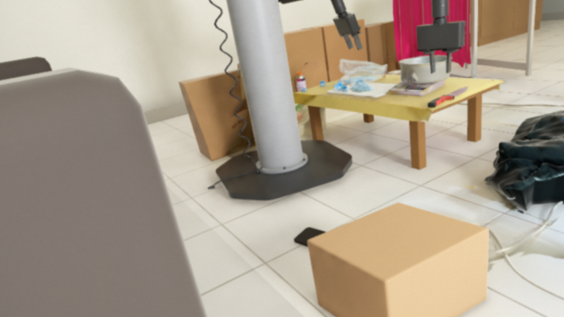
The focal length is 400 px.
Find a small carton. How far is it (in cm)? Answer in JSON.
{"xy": [426, 274], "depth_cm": 70.7}
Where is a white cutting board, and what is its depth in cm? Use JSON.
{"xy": [378, 90], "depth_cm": 164.6}
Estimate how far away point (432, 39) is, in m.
1.267
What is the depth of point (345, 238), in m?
0.800
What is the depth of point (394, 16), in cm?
287.9
